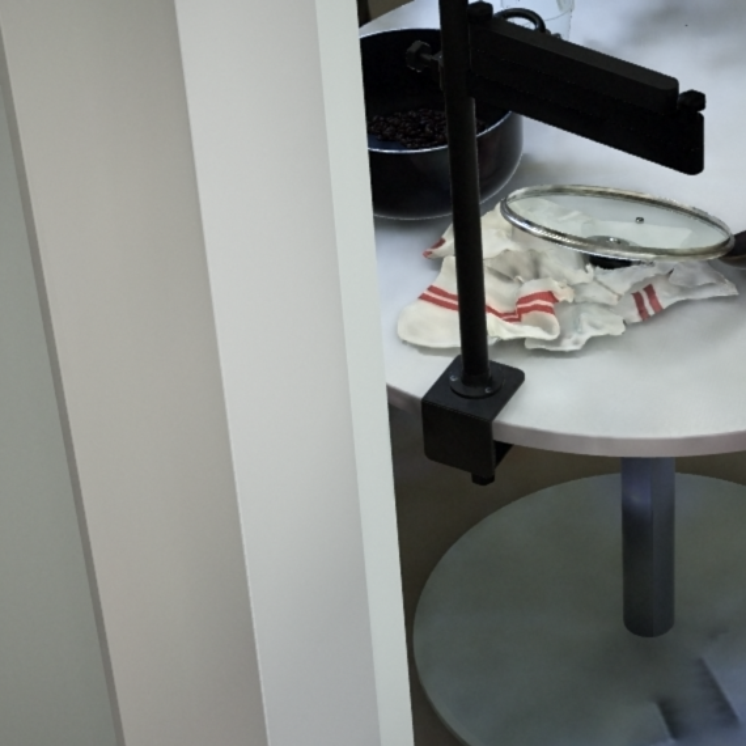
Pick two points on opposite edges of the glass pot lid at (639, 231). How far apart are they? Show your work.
True span: about 24.2 cm
Edge pixels: (502, 216), (733, 242)
Span in pixels = sqrt((733 - 502)^2 + (242 - 216)^2) = 232 px
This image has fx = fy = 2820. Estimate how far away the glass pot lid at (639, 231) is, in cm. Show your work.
Distance from the camera = focal length * true span / span in pixels = 2820 * 24.2 / 232 = 294.2 cm
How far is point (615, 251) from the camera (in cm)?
284.5
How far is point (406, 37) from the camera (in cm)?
318.4
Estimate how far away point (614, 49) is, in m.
3.317
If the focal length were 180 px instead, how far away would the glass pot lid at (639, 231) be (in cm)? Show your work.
Distance from the camera = focal length * true span / span in pixels = 180 * 24.2 / 232 = 18.8 cm
